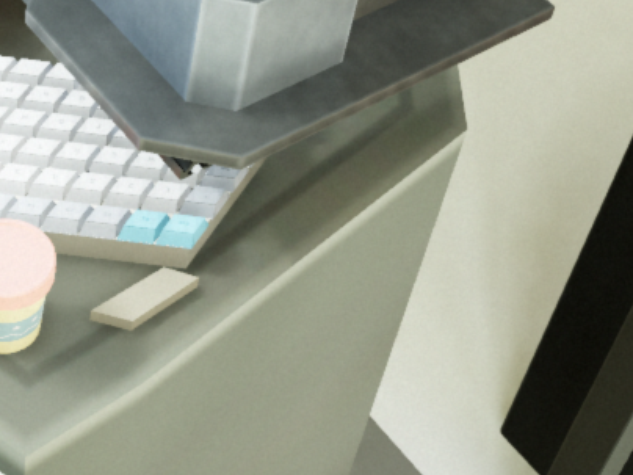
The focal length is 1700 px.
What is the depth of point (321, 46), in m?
0.747
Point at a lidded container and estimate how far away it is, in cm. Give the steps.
Pixel: (11, 297)
Opposite edges: (6, 219), (6, 352)
Size in the image = 352 - 219 = 133 px
Physical size ≈ 6.4 cm
Distance from the camera = focal length * physical size / size in the image = 1700 * 6.4 / 133 = 81.8 cm
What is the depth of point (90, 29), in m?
0.764
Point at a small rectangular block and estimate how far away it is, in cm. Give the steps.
Pixel: (132, 306)
Opposite edges: (105, 323), (188, 274)
Size in the image = sqrt((188 - 105)^2 + (323 - 274)^2) = 96 px
Physical size ≈ 4.9 cm
Distance from the camera = focal length * physical size / size in the image = 1700 * 4.9 / 96 = 86.8 cm
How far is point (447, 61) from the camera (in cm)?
77.9
